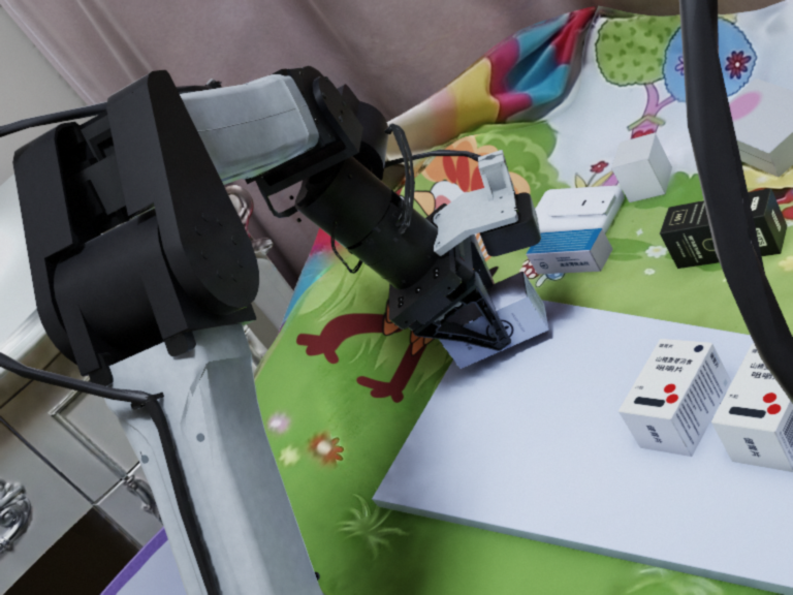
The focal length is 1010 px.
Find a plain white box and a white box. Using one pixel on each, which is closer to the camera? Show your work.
Plain white box: pixel (649, 177), depth ≈ 90.0 cm
White box: pixel (510, 304), depth ≈ 79.8 cm
Depths: 79.8 < 90.0
Closer: white box
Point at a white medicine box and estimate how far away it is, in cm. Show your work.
Location: (679, 373)
Edges: (647, 449), (703, 342)
Span in the image = √((703 − 647)² + (449 − 342)²) = 121 px
Physical span ≈ 8.0 cm
Distance = focal length × physical span ÷ span in the image = 1010 × 8.0 ÷ 121 = 66.8 cm
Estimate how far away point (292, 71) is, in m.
0.679
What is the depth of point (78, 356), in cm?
48.4
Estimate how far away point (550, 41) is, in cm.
105.2
